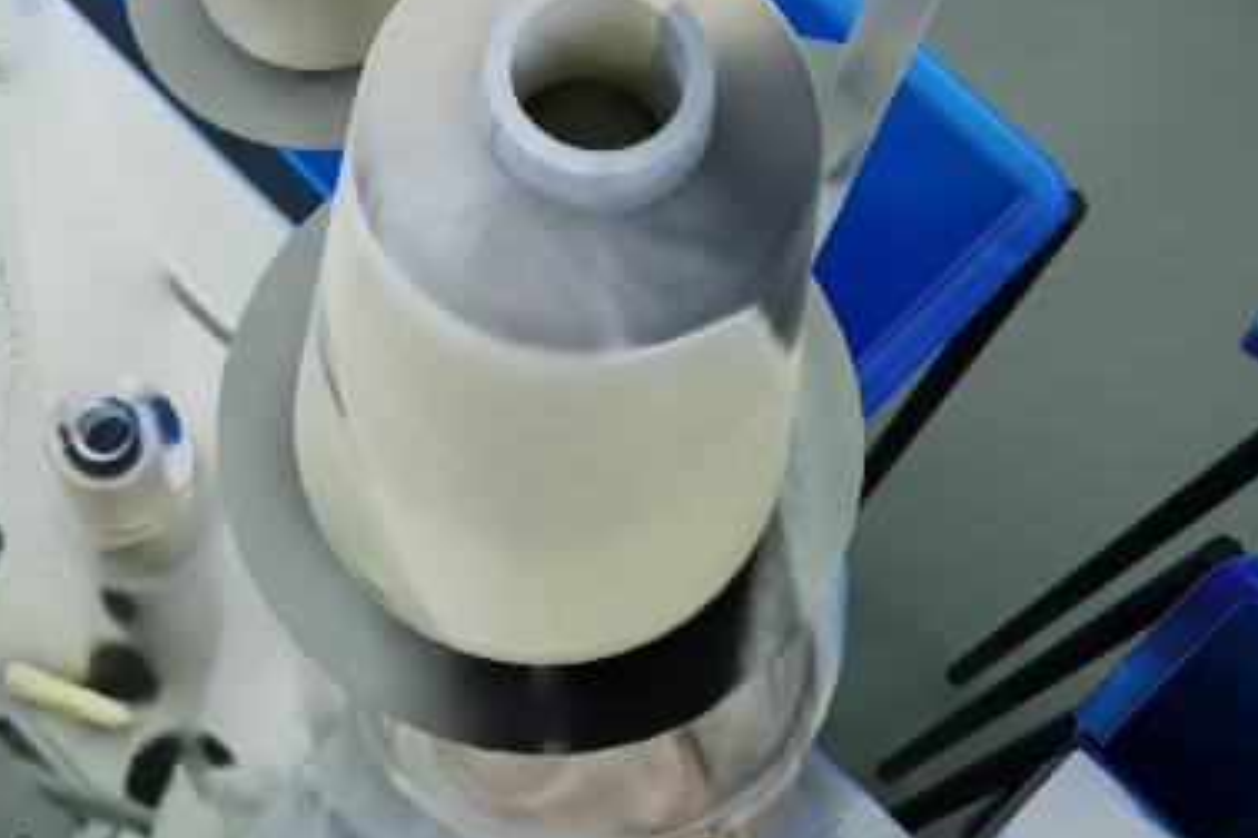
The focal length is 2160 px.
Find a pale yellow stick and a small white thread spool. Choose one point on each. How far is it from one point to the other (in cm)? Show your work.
Pale yellow stick: pixel (71, 702), depth ~ 84.1 cm
Small white thread spool: pixel (155, 469), depth ~ 79.2 cm
Offset across the image ~ 10.5 cm
Depth offset = 84.1 - 79.2 = 4.9 cm
Distance = sqrt(offset across the image**2 + depth offset**2) = sqrt(10.5**2 + 4.9**2) = 11.6 cm
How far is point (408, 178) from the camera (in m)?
0.393
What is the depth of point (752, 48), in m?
0.402
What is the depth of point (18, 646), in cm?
85.9
